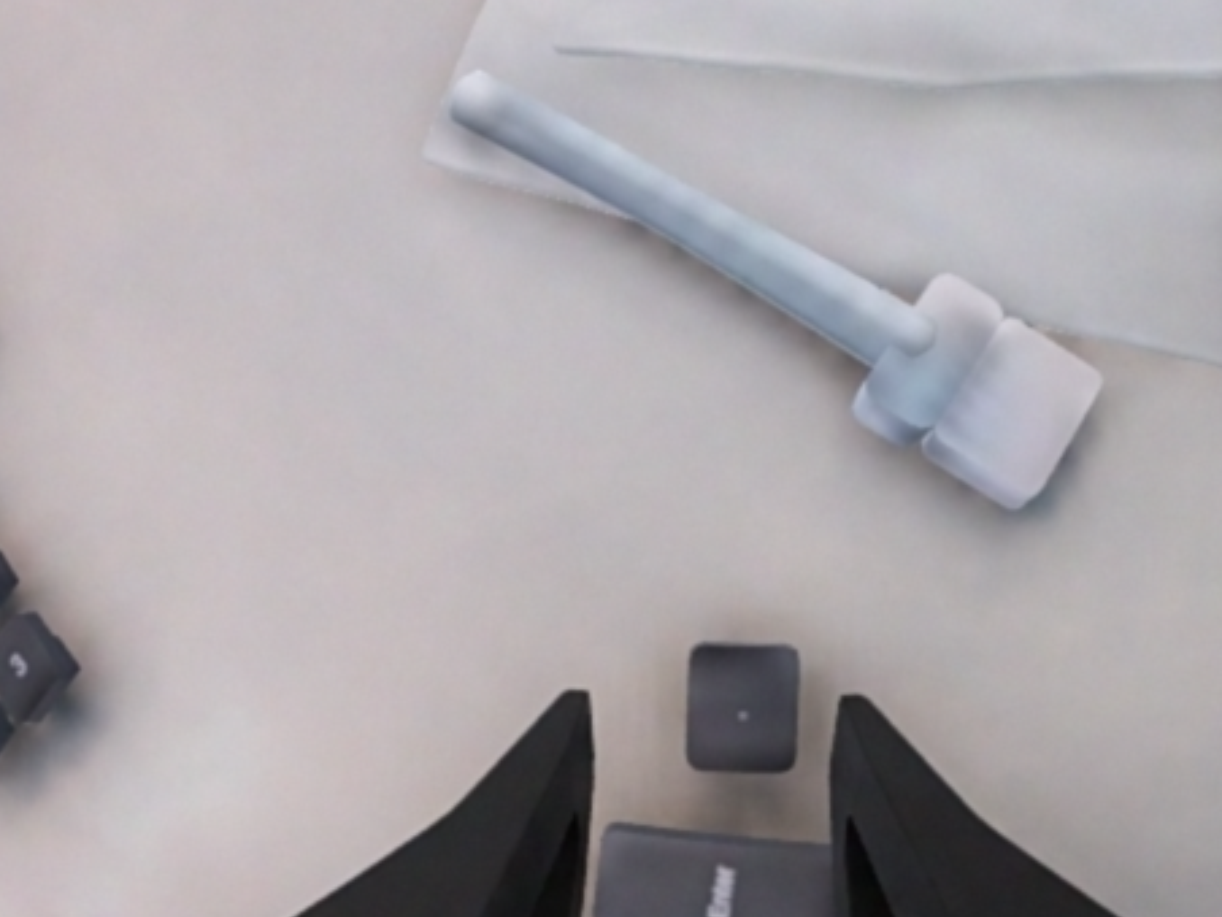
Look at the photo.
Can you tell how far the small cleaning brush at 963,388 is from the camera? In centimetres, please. approximately 13.7 cm
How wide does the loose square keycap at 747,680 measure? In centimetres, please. approximately 1.5 cm
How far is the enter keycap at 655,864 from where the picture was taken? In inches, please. approximately 4.8 in
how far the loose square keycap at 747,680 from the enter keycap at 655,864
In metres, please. approximately 0.030 m
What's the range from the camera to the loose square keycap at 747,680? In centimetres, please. approximately 12.5 cm
